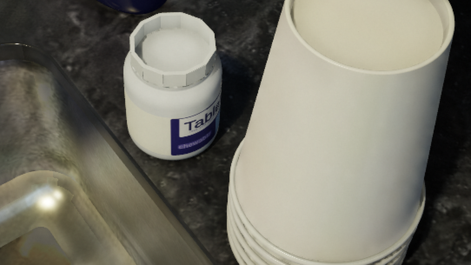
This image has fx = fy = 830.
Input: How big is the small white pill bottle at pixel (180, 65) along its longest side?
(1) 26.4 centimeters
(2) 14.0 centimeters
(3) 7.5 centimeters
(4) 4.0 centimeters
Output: 3
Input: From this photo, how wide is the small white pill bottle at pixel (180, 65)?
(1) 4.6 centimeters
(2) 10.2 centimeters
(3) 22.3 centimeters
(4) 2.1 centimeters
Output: 1
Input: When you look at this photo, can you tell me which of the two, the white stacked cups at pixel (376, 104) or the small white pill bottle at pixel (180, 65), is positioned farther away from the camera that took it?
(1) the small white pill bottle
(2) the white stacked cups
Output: 1
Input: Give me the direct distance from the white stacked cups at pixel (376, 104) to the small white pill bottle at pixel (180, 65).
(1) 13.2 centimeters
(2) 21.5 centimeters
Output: 1
